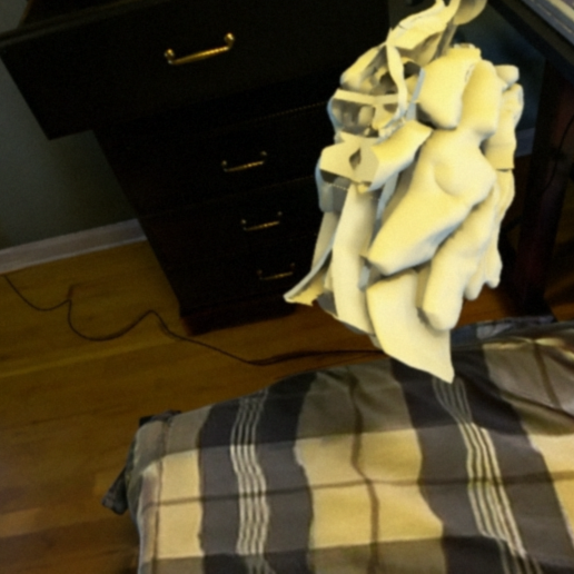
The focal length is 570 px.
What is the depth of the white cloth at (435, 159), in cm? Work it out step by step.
True size ≈ 13.9 cm
Endpoints: (335, 136), (512, 177)
Apparent size = √((512 - 335)² + (177 - 136)²) = 182 px
Distance = focal length · true size / apparent size = 570 · 13.9 / 182 = 43.5 cm
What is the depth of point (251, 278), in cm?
164.5
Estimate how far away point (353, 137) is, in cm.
41.9
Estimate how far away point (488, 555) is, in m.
0.699
